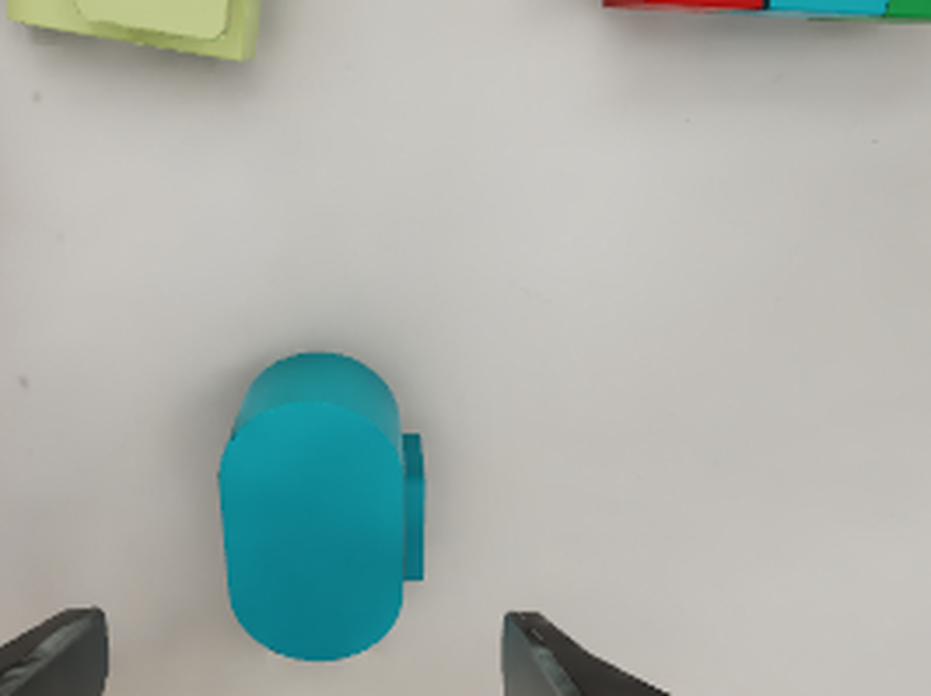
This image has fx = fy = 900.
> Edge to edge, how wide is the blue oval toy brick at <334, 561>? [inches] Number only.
1.7
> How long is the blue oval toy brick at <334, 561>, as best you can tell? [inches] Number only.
2.7
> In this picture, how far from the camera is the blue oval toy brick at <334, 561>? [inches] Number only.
7.6
